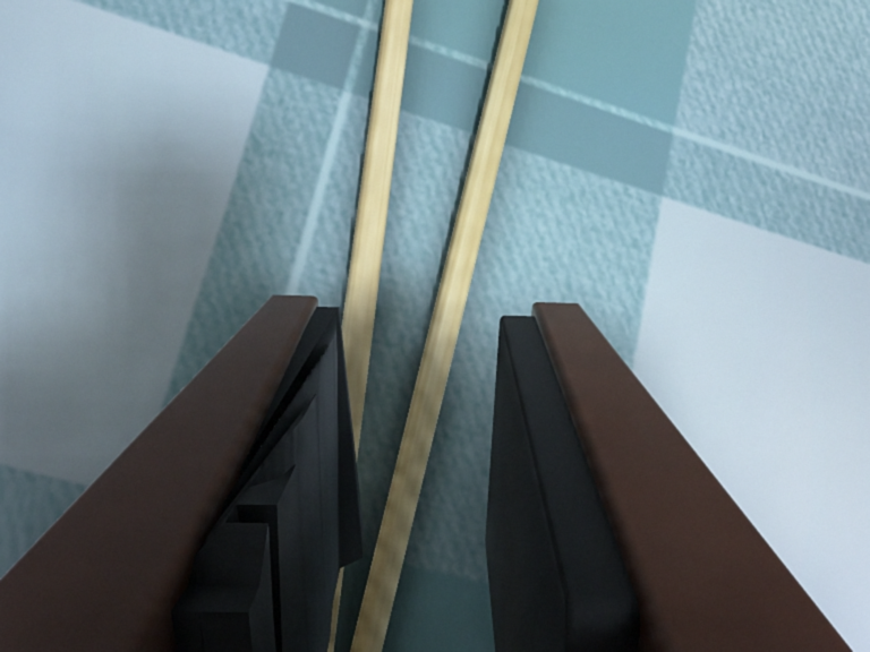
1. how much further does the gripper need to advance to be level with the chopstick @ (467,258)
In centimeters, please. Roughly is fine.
5
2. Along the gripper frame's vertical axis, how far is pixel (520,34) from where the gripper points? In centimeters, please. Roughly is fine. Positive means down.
-4
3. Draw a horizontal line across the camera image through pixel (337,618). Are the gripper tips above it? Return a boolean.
true
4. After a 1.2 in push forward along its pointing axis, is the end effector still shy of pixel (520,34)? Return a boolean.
true
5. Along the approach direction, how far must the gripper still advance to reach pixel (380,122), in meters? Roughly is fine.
0.06
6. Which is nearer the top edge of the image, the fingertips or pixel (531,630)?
the fingertips
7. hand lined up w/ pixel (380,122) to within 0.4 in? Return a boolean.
false
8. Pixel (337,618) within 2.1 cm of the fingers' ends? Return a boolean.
false
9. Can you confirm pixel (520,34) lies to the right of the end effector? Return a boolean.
true
